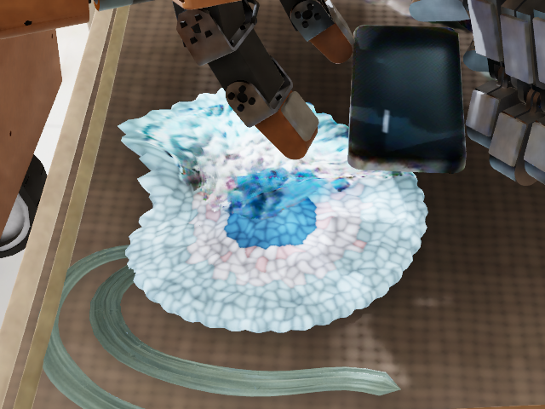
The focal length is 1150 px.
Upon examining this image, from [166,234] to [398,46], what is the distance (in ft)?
0.60

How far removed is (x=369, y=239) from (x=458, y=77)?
109 millimetres

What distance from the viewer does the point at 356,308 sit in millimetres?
647

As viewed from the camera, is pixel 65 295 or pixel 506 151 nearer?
pixel 506 151

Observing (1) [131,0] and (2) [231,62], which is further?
(2) [231,62]

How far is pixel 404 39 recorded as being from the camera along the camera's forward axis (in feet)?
2.31

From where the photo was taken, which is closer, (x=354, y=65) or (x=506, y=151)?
(x=506, y=151)

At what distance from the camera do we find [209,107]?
2.535 feet

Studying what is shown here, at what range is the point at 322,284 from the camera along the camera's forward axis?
64.9cm

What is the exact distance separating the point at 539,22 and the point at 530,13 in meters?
0.02

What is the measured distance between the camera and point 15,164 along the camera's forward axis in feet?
2.90

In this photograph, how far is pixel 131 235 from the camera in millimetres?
681

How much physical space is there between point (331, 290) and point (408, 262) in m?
0.05

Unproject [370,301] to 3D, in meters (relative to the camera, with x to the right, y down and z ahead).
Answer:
(0.055, 0.054, 0.646)

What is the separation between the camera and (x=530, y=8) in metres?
0.57

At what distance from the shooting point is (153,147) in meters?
0.74

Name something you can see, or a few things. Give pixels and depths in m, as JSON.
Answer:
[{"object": "green strip", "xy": [85, 393], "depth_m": 0.594}, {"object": "black phone", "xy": [394, 127], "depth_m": 0.644}]

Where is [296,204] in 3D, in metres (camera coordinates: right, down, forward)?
(0.015, 0.000, 0.701)
